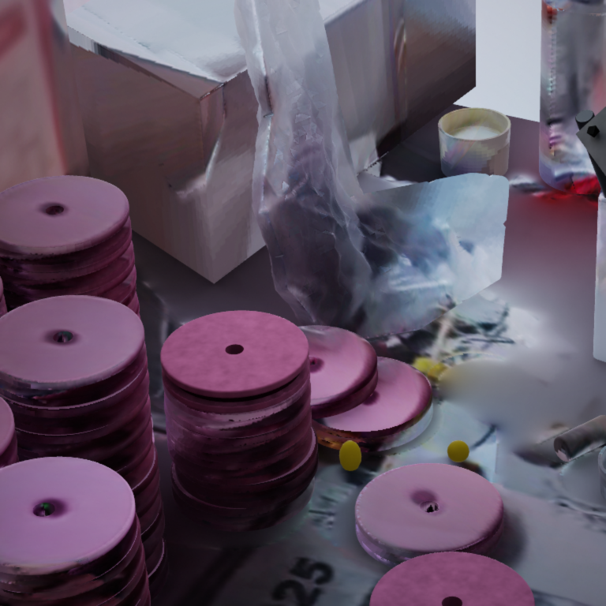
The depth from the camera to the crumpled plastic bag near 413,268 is 1.42 m.
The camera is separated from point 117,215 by 1.20 m.
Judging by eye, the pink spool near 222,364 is 1.19 m from the camera.
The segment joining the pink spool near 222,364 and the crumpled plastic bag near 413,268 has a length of 0.27 m.
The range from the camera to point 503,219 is 1.46 m.
